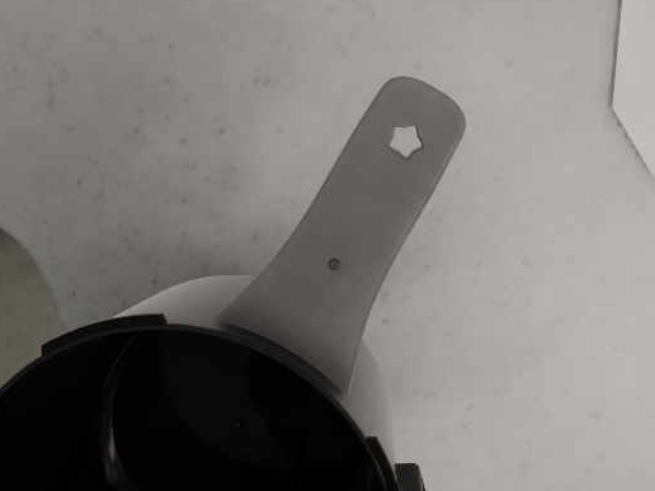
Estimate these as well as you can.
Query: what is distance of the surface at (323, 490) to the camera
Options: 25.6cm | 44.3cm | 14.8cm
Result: 25.6cm
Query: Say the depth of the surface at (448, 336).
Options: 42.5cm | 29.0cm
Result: 29.0cm
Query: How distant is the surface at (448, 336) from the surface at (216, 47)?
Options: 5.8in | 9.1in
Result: 5.8in
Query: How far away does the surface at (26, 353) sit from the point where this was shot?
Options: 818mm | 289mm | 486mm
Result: 486mm
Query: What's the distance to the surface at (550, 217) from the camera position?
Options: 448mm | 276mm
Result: 276mm
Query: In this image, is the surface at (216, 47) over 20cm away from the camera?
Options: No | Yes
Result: Yes
